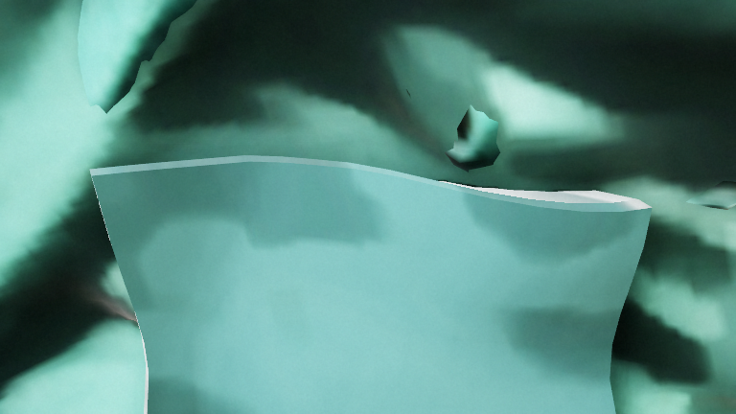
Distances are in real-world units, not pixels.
Euclidean distance the point at (676, 398) to the point at (149, 201):
4.9 centimeters
depth of the point at (676, 398):
7.5 centimeters
the point at (186, 201) camera distance:
7.1 centimeters
